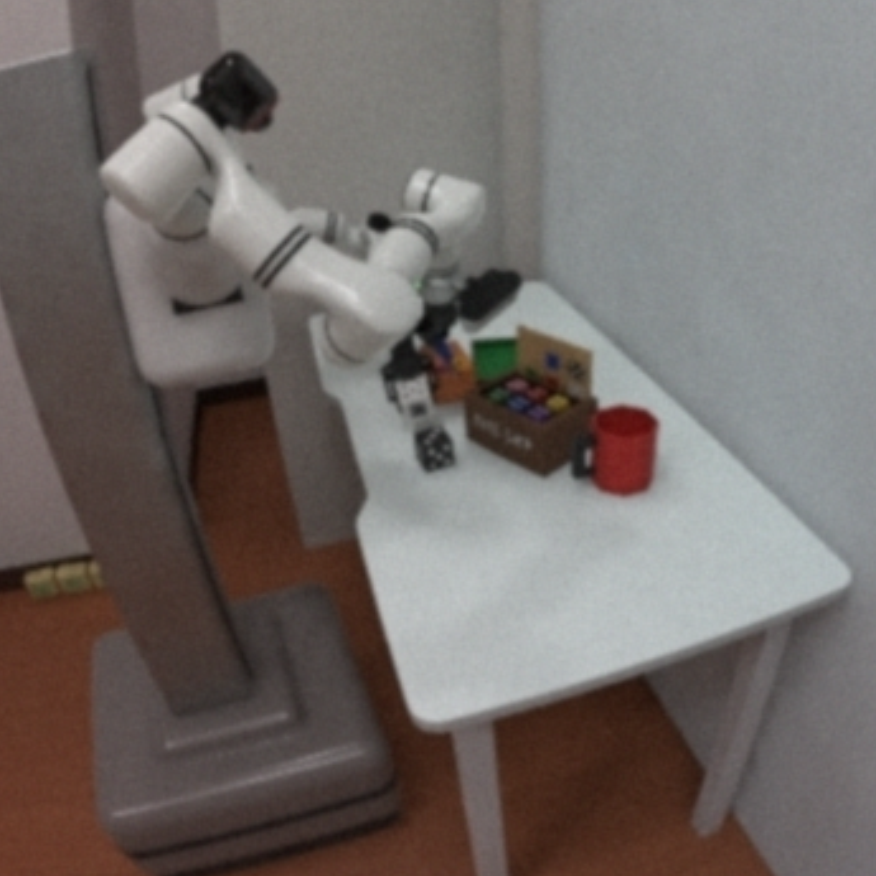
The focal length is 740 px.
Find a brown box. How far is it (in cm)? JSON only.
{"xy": [554, 453], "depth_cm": 108.3}
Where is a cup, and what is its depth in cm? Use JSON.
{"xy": [618, 443], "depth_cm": 100.6}
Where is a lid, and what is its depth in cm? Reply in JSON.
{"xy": [567, 369], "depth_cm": 112.8}
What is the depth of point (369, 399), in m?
1.30
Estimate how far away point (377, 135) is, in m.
1.59
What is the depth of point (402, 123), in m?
1.60
